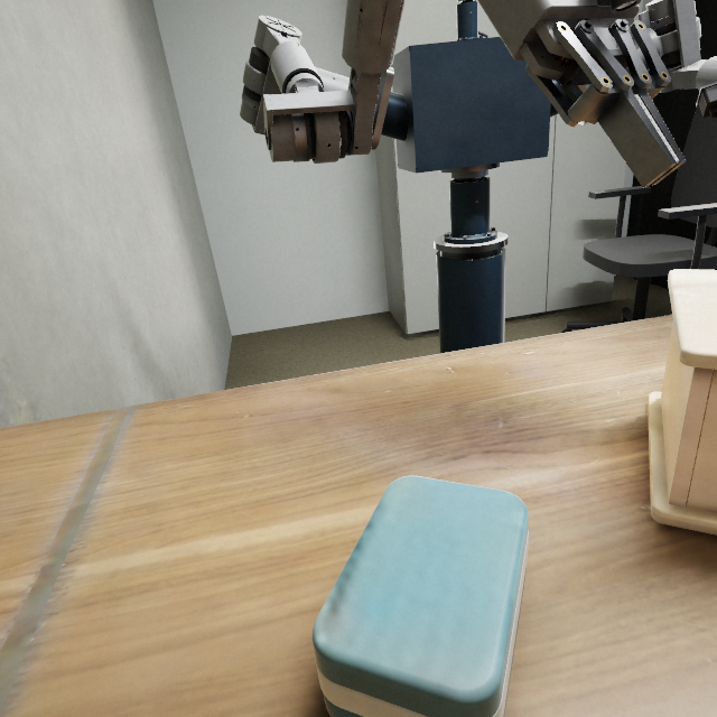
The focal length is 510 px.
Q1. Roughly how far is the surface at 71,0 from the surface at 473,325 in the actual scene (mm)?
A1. 1249 mm.

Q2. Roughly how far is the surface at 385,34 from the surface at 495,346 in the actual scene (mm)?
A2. 336 mm.

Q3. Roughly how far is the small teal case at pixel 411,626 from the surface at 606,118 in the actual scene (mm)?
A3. 334 mm.

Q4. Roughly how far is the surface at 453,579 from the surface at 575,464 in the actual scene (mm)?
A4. 176 mm.

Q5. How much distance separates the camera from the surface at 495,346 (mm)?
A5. 547 mm.

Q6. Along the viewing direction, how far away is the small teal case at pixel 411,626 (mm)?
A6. 203 mm.

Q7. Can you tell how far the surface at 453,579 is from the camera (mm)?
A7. 221 mm.

